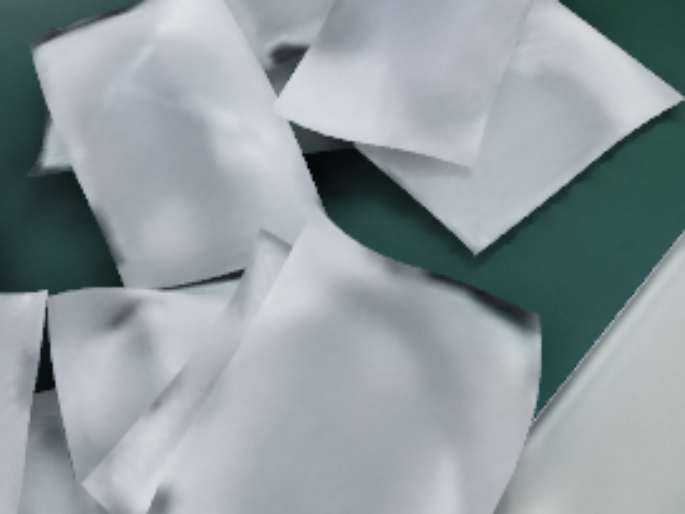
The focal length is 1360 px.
1. What depth does the camera see the white packet at pixel [577, 119] at? Reply in plain English.
About 0.397 m from the camera.
2. Is the camera more than 0.4 m away from the surface at [288, 316]? (yes/no)
No
3. Where along the depth axis is the surface at [142, 346], counting from the camera? Reply in plain English.
Its depth is about 0.315 m.
4. Checking: how far is the surface at [107, 401] from my camera right now? Reply in plain English.
It's roughly 0.306 m from the lens.
